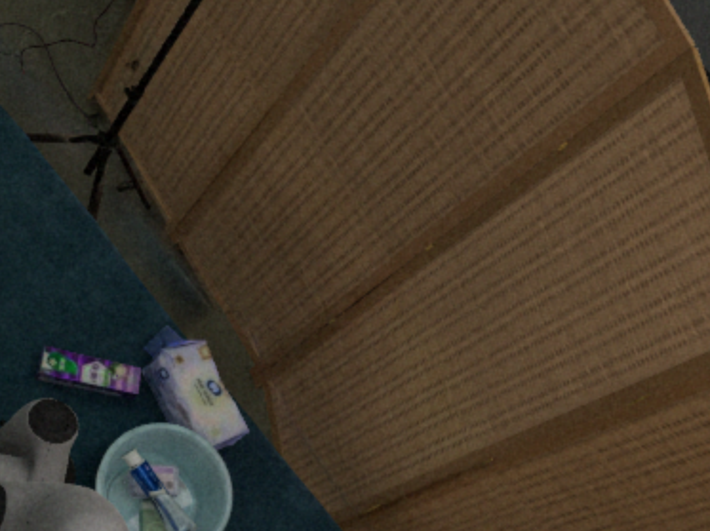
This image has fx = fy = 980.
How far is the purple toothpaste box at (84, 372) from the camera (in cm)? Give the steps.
Actual size ≈ 18.6 cm
Opposite edges: (38, 362), (138, 385)
Apparent size = √((138 − 38)² + (385 − 362)²) = 103 px
Distance = focal length × actual size ÷ apparent size = 980 × 18.6 ÷ 103 = 177.0 cm
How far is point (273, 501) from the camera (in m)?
2.000
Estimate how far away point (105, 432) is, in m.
1.852
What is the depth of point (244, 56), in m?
2.399
